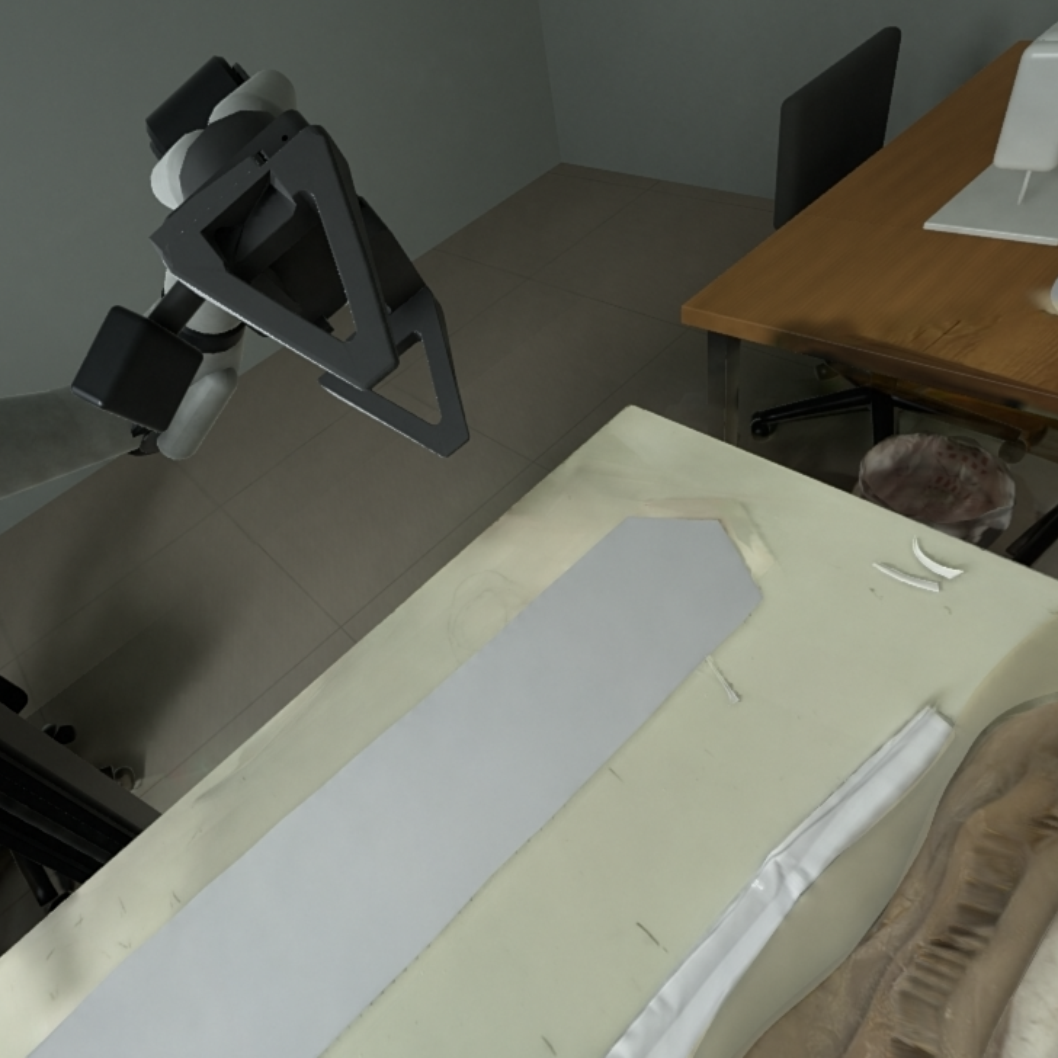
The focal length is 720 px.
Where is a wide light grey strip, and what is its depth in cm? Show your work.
Pixel: (451, 759)
Endpoints: (348, 763), (469, 899)
Size in pixels = sqrt((469 - 348)**2 + (899 - 763)**2) = 182 px
Physical size ~ 14.8 cm
Distance = focal length * physical size / size in pixels = 720 * 14.8 / 182 = 58.5 cm
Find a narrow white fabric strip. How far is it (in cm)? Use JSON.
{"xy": [906, 760], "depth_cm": 49.5}
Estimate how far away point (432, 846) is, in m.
0.542
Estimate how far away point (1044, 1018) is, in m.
0.364
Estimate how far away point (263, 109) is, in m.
0.298
